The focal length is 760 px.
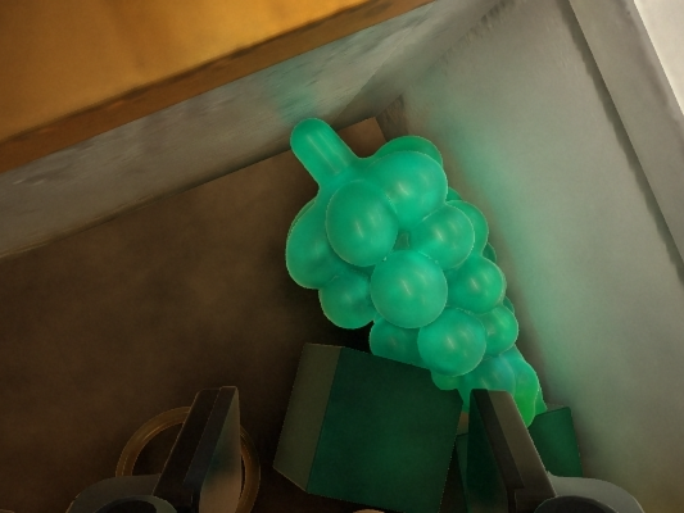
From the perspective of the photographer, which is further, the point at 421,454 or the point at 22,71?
the point at 421,454

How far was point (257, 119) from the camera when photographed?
134 mm

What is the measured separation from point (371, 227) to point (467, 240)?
20 millimetres

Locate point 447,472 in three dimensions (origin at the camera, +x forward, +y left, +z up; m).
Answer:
(0.157, -0.022, -0.045)

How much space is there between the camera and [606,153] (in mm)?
117

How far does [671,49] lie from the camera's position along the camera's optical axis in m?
0.09

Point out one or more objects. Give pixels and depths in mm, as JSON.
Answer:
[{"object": "green toy", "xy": [383, 253], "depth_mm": 144}, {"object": "green block", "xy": [349, 450], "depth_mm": 151}, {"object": "ring", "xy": [177, 414], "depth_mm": 165}]

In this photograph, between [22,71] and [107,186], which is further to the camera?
[107,186]

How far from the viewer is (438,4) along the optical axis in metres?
0.11

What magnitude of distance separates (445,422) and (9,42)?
0.11m

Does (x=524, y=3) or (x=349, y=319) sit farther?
(x=349, y=319)

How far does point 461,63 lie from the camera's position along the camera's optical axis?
14.7 centimetres

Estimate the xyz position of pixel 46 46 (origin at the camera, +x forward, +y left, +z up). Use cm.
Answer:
(7.7, 3.0, 2.1)

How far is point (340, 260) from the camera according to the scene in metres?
0.15

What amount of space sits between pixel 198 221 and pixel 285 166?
0.96 inches

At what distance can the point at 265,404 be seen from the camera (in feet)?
0.57

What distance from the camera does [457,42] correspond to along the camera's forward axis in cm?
14.5

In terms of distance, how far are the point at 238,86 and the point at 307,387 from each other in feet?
0.27
